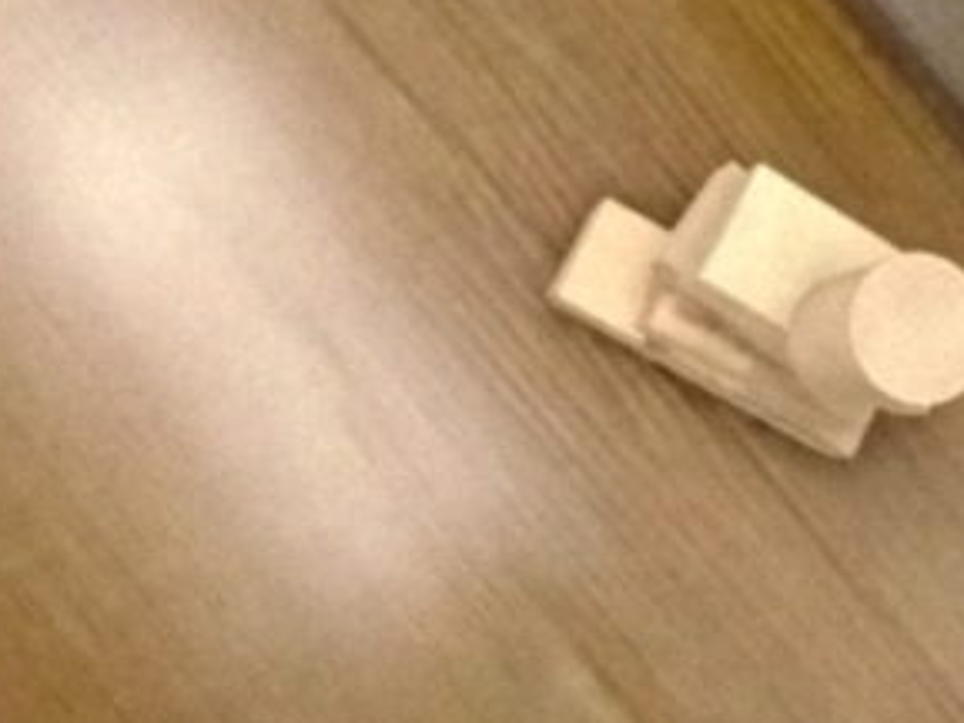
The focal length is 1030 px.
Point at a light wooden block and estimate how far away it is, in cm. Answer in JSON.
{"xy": [754, 366], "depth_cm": 25.5}
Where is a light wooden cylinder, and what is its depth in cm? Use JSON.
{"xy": [932, 312], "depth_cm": 19.9}
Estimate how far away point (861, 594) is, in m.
0.283
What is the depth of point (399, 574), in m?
0.267
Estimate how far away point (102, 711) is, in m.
0.255
